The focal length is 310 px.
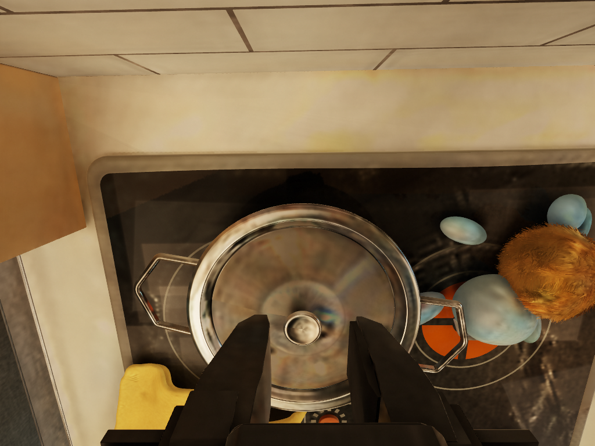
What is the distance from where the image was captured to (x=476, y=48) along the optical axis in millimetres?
108

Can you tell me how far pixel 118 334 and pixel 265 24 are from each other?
17.7 cm

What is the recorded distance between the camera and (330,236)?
0.128 m

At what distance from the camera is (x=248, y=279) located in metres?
0.132

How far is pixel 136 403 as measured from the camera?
0.595 feet

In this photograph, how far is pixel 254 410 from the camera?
0.232 feet

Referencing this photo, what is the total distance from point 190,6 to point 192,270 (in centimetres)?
12.4

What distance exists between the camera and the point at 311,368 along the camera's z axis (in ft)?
0.470

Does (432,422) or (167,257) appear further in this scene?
(167,257)

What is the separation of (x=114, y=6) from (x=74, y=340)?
0.616 ft

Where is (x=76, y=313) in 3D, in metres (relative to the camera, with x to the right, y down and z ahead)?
(-0.127, 0.052, 0.177)

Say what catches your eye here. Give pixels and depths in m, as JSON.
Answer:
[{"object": "steel pot", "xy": [404, 319], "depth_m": 0.134}, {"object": "plush toy", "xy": [532, 288], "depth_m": 0.131}]

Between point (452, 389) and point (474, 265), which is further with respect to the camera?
point (452, 389)

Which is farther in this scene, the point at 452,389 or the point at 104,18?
the point at 452,389

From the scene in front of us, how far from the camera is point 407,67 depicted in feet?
0.444

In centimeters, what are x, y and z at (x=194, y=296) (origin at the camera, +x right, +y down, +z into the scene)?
(-4.5, 3.2, 13.2)

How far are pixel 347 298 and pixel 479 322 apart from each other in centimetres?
6.3

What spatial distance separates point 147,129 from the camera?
0.148 m
